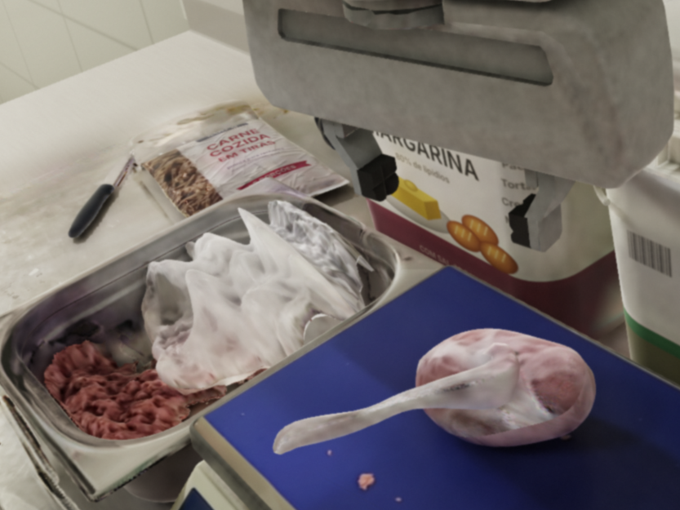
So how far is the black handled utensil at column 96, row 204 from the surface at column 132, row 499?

48.5 cm.

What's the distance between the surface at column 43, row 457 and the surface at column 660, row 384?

49.8 cm.

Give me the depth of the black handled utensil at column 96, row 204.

112.3 cm.

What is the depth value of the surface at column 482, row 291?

67.2 cm.

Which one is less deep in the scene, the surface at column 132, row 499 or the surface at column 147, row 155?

The surface at column 132, row 499.

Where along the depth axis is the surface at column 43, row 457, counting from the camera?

78.6 cm.

